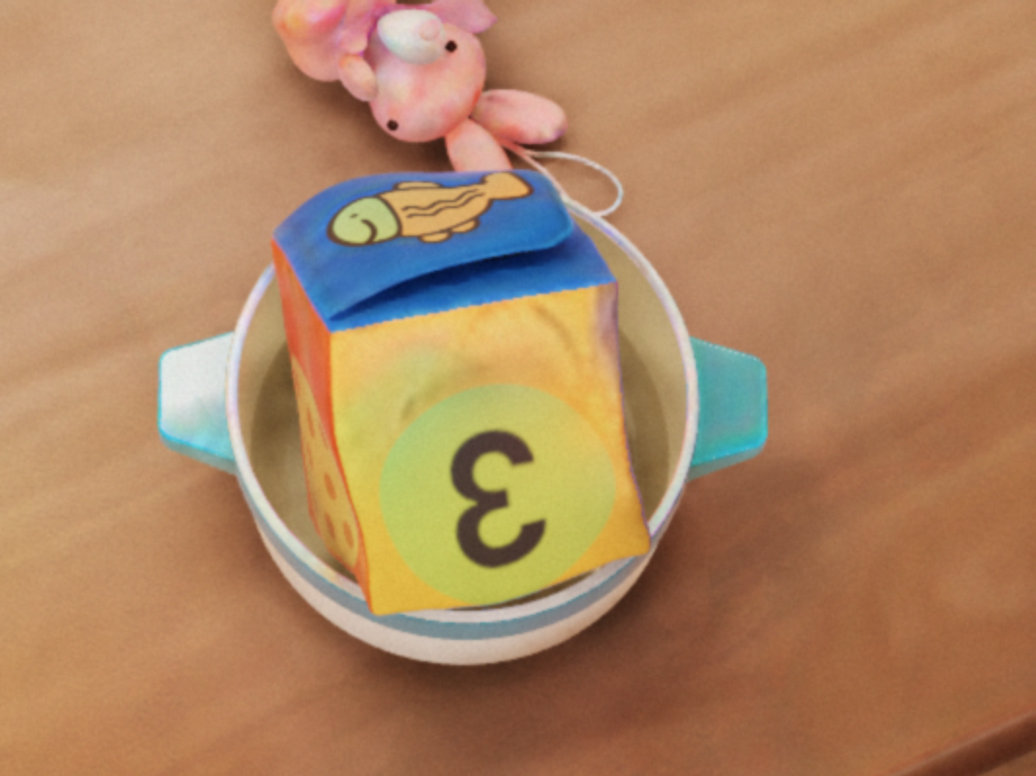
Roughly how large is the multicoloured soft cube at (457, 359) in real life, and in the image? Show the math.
Actual size ≈ 11.3 cm
Edge pixels: (431, 173), (492, 604)
Size in the image = √((492 − 431)² + (604 − 173)²) = 435 px
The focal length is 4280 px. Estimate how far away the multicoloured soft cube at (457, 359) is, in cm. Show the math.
Distance = focal length × actual size ÷ size in the image = 4280 × 11.3 ÷ 435 = 111.2 cm
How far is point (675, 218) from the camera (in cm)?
119.8
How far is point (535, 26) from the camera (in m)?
1.22
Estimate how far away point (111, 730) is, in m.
1.15
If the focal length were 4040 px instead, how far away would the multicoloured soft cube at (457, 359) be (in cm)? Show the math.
Distance = focal length × actual size ÷ size in the image = 4040 × 11.3 ÷ 435 = 104.9 cm
